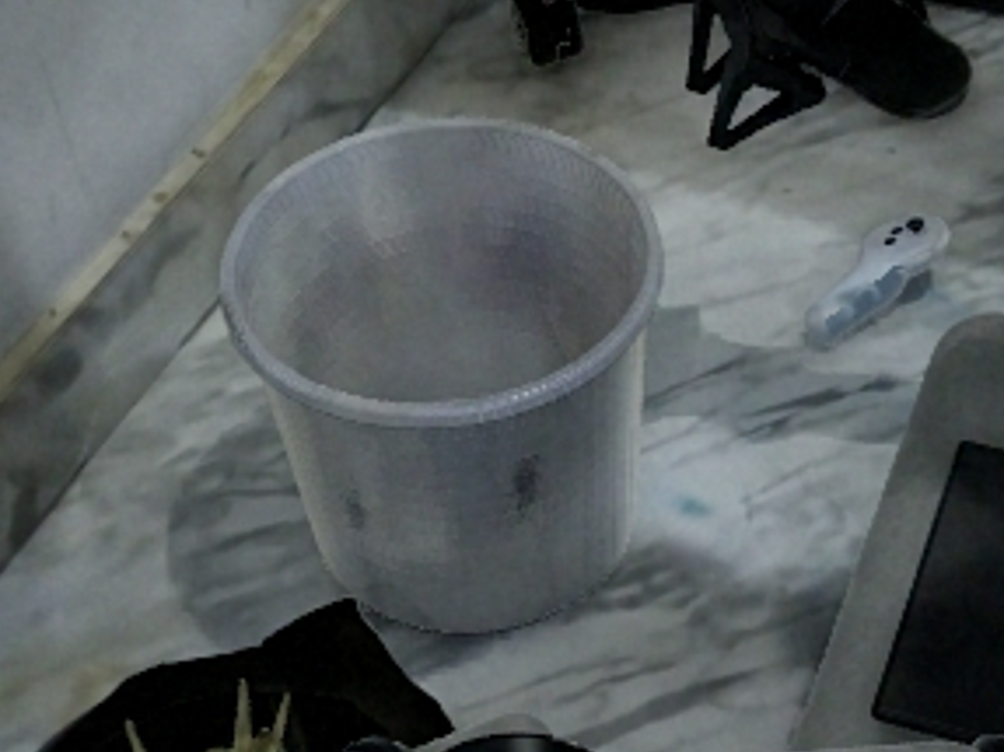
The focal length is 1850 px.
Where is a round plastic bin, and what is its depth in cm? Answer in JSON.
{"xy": [498, 355], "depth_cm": 133.7}
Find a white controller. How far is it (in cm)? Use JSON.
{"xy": [837, 313], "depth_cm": 137.8}
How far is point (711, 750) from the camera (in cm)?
117.4
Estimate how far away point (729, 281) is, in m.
1.446
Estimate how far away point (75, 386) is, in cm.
128.8
